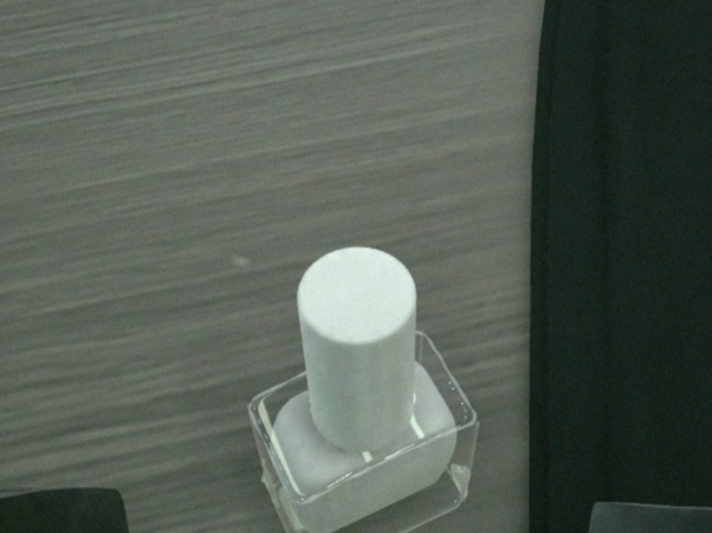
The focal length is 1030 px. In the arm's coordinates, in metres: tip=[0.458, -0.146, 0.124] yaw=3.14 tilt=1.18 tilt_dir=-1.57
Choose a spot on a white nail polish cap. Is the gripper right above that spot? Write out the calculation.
White nail polish cap: pixel (345, 311)
Where the gripper would land: below the image
Error right in the image: about -0.002 m
Error up in the image: about 0.029 m
Image right, in the arm's axes = (cos(yaw), sin(yaw)) = (cos(3.14), sin(3.14)) = (-1.000, 0.002)
Image up, in the arm's axes = (-sin(yaw), cos(yaw)) = (-0.002, -1.000)
Move = error right * image right + error up * image up = -0.002 * (-1.000, 0.002) + 0.029 * (-0.002, -1.000) = (0.002, -0.029) m
Goal = tip + move = (0.458, -0.146) + (0.002, -0.029) = (0.460, -0.175) m
Distance to move = sqrt(0.002^2 + (-0.029)^2) = 0.029 m
Lined up (within 0.02 m)? 0.029 >= 0.02, so no
